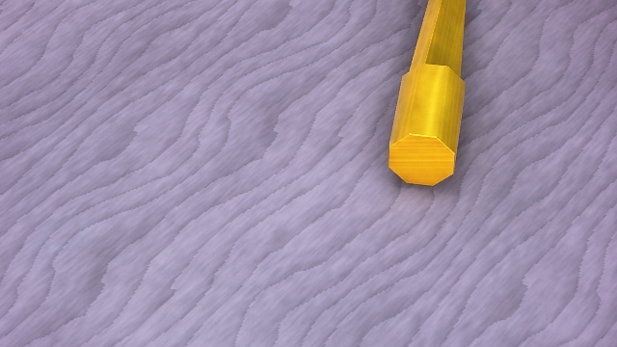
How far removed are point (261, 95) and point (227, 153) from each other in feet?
0.07

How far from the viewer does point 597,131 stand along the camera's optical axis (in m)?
0.37

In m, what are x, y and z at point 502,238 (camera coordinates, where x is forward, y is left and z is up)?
(0.350, -0.046, -0.015)

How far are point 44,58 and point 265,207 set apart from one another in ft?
0.27

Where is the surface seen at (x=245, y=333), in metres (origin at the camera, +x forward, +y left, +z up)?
(0.331, 0.014, -0.036)

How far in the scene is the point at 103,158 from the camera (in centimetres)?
37.0

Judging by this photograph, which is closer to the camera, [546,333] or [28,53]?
[546,333]

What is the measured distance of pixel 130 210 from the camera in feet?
1.17

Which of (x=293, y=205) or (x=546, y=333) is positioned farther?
(x=293, y=205)

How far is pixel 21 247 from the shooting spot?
350 millimetres

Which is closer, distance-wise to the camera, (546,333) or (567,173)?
(546,333)

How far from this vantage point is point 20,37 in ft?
1.32

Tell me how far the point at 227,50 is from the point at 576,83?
0.308 ft

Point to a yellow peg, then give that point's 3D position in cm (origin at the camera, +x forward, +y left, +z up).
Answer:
(434, 133), at (34.9, -3.0, 1.0)

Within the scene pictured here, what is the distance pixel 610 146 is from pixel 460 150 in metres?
0.04

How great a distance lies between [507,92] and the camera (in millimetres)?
385

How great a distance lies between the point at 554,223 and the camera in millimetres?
353

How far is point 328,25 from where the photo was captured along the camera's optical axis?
0.41m
